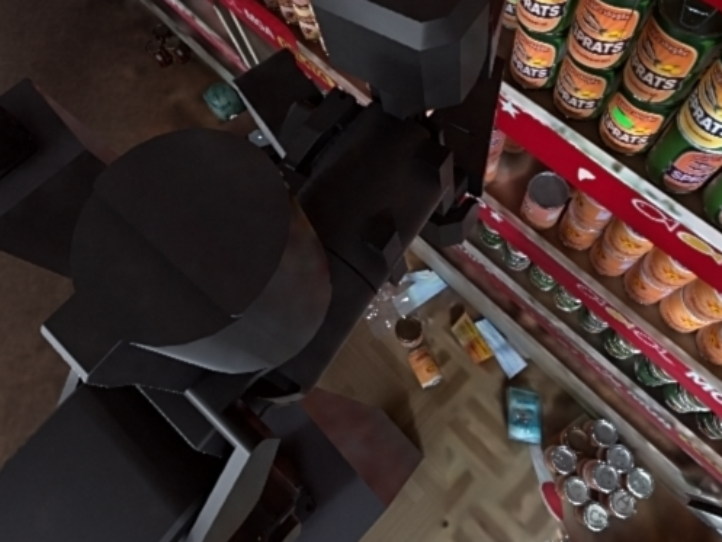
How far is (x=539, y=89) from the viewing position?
1.715 feet

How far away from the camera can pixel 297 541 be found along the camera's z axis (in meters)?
0.464

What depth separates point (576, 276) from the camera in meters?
0.727

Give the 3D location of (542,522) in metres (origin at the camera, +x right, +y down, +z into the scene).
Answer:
(0.391, 0.511, 1.279)

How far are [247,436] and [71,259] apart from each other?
74 millimetres

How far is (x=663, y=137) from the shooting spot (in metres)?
0.450

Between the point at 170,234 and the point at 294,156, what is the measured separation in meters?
0.101

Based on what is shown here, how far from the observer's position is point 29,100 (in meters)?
0.612

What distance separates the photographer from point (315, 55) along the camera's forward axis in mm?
869

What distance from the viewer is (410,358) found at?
135.5cm

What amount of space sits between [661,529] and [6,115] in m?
1.387

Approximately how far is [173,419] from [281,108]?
5.15 inches

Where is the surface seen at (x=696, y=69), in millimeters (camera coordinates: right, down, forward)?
(241, -147, 365)

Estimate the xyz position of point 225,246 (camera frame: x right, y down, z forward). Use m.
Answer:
(-0.032, -0.008, 0.135)

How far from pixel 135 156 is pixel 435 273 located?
1.318 metres

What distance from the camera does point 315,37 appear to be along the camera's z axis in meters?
0.897

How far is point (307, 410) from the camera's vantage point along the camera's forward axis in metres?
0.495
